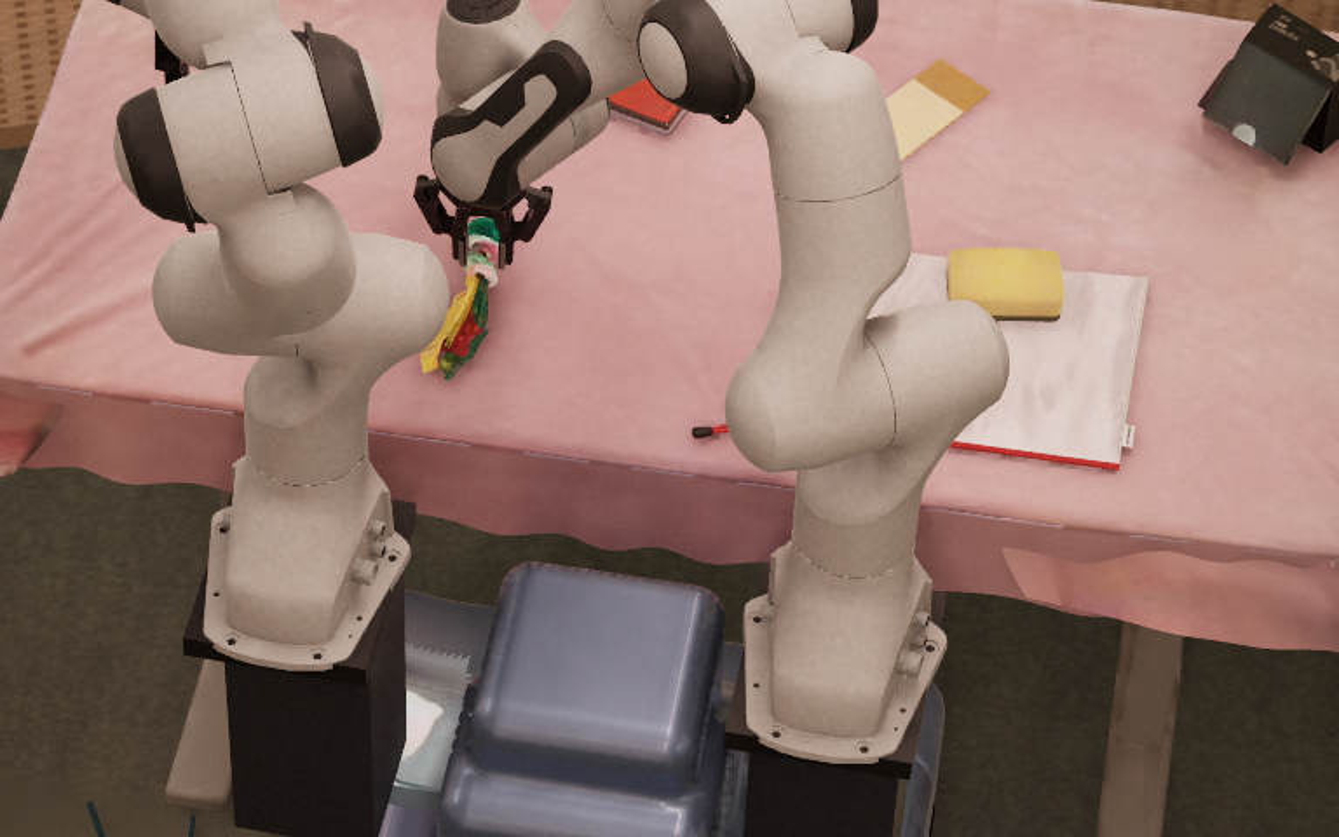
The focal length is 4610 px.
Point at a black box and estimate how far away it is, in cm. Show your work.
Position in the image: (1280, 56)
Opposite edges: (1252, 146), (1322, 33)
Apparent span = sqrt((1322 - 1252)^2 + (146 - 33)^2) = 133 px
Actual span ≈ 13.9 cm
Depth = focal length * actual span / apparent span = 4610 * 13.9 / 133 = 481.8 cm
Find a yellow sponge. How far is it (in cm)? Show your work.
Position in the image: (1038, 290)
Opposite edges: (946, 281), (1063, 286)
Apparent span = sqrt((1063 - 946)^2 + (286 - 281)^2) = 117 px
Actual span ≈ 11.4 cm
Depth = focal length * actual span / apparent span = 4610 * 11.4 / 117 = 449.2 cm
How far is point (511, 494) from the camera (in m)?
4.43
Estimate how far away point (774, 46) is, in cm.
385.4
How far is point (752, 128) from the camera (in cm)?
467.5
